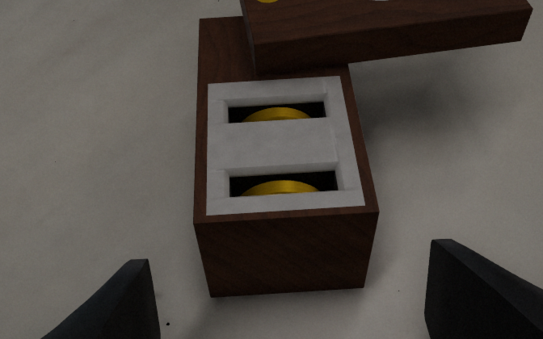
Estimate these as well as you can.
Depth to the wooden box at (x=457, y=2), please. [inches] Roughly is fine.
Estimated at 6 inches.
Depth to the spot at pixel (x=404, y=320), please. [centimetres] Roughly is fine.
Roughly 15 centimetres.
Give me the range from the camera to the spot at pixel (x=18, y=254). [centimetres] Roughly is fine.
Around 17 centimetres.
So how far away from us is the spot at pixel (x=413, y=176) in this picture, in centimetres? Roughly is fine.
18 centimetres from the camera.
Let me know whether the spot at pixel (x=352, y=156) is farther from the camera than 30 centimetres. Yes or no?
no
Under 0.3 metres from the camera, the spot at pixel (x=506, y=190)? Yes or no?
yes
